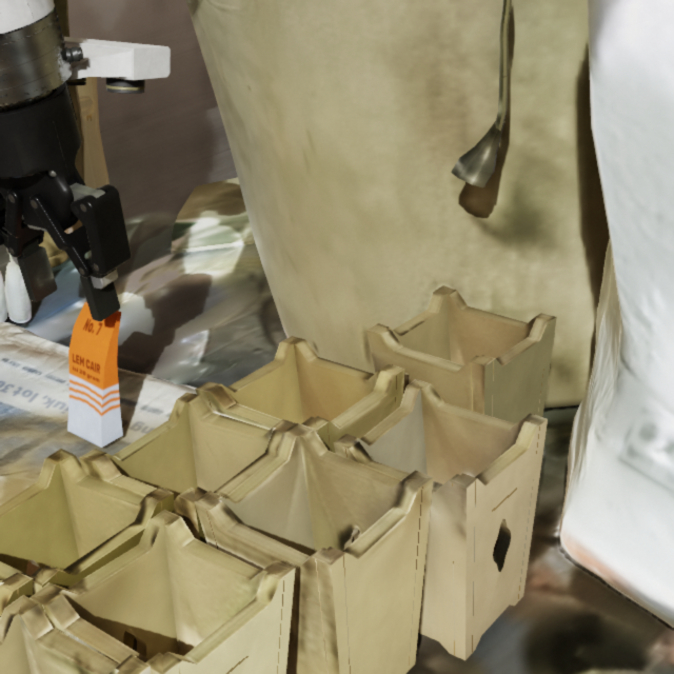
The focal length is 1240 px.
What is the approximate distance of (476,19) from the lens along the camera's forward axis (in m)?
0.782

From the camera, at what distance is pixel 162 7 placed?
2291mm

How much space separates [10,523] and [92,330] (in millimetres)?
283

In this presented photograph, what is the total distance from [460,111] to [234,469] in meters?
0.278

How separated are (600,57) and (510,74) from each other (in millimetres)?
222

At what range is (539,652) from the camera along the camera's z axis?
0.739 metres

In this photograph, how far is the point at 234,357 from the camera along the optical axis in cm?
108.5

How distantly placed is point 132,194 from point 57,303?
0.296 metres

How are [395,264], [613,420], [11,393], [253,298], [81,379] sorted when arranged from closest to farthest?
[613,420] < [395,264] < [81,379] < [11,393] < [253,298]

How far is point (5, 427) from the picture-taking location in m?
1.009

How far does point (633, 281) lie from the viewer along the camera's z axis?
2.062ft

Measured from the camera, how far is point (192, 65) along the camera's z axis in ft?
6.334

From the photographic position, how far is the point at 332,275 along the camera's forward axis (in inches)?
37.08

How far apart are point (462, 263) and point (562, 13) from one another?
0.621 feet

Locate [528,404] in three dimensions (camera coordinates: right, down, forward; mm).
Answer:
(131, 46, 847)

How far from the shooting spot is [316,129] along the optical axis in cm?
87.4

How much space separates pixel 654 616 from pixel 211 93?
4.011 feet

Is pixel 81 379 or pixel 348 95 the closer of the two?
pixel 348 95

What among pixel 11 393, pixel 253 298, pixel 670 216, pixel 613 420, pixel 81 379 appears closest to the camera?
pixel 670 216

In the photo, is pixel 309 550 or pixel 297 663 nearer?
pixel 297 663

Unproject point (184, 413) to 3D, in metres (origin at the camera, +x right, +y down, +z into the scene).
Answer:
(-0.094, 0.047, 0.768)

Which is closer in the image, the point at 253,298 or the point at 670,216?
the point at 670,216

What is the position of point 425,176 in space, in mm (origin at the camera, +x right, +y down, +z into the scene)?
(61, -110, 849)
